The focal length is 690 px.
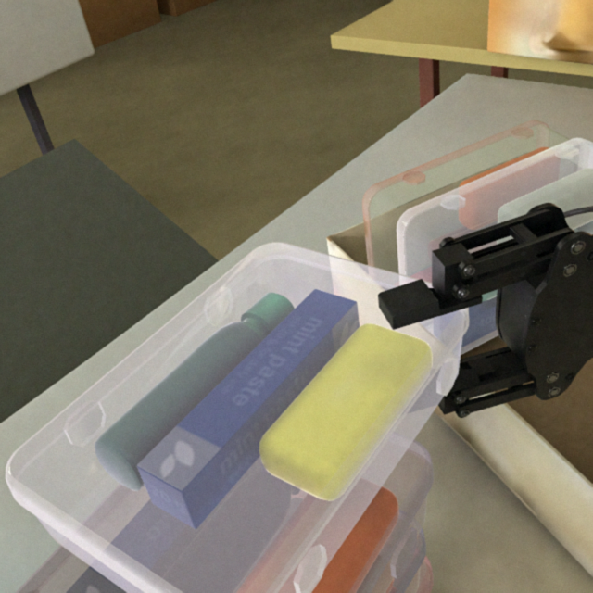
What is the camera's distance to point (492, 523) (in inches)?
14.74

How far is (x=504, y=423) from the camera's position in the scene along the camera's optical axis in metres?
0.366

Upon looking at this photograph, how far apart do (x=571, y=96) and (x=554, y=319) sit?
1.938 ft

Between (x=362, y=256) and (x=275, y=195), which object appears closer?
(x=362, y=256)

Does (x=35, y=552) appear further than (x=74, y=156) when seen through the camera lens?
No

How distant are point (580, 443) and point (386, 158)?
15.83 inches

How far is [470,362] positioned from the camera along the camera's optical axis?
1.000 ft

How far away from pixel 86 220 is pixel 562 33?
604 millimetres

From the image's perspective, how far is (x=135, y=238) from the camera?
2.610 feet

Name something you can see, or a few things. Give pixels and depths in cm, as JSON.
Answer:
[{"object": "packed clear tub", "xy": [195, 498], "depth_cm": 21.3}]

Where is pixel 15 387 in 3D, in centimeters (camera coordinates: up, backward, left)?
(-8.2, -61.9, 25.3)

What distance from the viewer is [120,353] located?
0.534 meters

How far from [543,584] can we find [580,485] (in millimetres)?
61

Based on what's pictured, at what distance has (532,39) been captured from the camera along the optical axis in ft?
2.675

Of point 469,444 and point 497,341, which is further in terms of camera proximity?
point 497,341

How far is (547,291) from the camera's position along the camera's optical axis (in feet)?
0.876

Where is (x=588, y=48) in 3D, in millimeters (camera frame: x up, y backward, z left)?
(281, -780, -332)

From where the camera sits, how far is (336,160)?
87.43 inches
